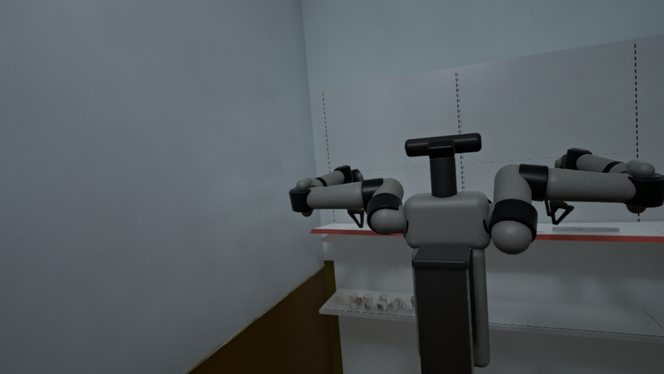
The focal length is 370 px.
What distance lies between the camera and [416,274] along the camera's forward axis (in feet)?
2.50

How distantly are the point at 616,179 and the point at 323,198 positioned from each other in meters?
0.71

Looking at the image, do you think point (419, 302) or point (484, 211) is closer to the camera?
point (419, 302)

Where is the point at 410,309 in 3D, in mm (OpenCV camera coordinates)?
(379, 588, 1774)

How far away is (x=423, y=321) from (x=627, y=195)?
53.3cm

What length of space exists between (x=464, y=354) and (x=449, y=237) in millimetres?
252

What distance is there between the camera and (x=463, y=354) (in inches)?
29.27

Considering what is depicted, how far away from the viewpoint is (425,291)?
76.0 cm

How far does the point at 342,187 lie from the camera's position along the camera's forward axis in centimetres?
106.4

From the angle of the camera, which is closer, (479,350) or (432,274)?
(432,274)

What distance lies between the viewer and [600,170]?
97.0 centimetres

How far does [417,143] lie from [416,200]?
0.14 meters

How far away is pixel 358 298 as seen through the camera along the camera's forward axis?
190.5 cm

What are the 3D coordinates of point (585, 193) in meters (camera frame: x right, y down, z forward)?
(0.573, 0.014, 0.835)

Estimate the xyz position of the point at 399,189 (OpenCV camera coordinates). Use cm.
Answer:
(18.7, 0.8, 102.0)

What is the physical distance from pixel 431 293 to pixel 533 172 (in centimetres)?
38.9

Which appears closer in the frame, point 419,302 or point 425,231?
point 419,302

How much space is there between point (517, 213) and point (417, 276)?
0.830 ft

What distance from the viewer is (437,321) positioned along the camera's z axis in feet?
2.48

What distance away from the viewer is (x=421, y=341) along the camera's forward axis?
0.78 m

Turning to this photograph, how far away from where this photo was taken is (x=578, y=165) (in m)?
1.06
